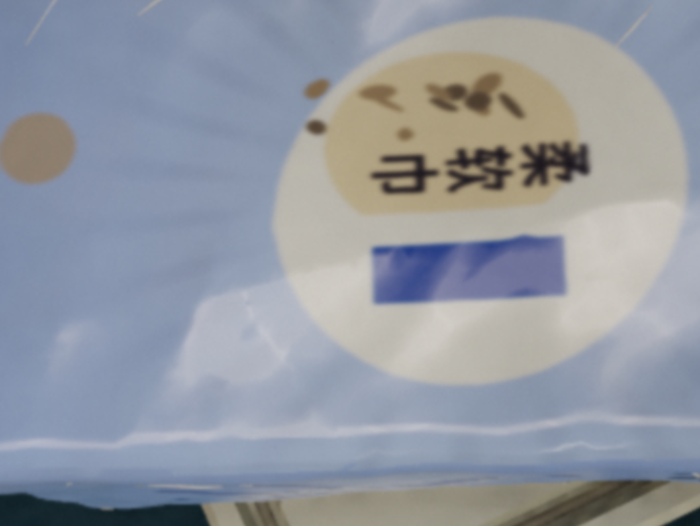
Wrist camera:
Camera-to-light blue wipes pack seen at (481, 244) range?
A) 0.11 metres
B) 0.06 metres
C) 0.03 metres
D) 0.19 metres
D

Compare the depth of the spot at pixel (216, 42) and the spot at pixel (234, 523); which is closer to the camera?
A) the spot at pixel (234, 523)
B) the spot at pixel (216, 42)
B

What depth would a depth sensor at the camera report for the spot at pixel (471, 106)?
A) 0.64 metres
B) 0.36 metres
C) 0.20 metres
C

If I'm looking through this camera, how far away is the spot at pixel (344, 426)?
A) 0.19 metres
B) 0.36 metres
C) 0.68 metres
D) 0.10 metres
A

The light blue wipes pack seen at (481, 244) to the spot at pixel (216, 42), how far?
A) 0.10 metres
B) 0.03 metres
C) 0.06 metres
C

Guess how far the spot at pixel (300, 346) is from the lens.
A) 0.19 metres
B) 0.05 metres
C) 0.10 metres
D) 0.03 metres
A

